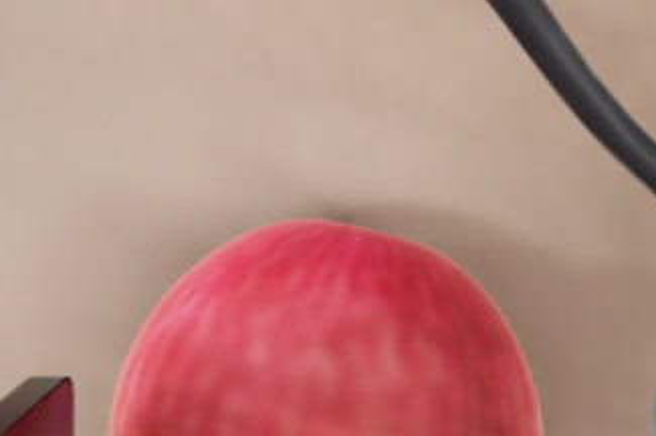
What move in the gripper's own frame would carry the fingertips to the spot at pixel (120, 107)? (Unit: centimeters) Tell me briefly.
Travel 5.0 centimetres left, 5.3 centimetres up and 5.2 centimetres forward.
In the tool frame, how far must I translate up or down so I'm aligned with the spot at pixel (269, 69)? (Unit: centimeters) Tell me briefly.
Go 6.1 centimetres up.
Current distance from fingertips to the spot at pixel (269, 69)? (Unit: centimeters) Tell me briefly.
I estimate 8.3 centimetres.
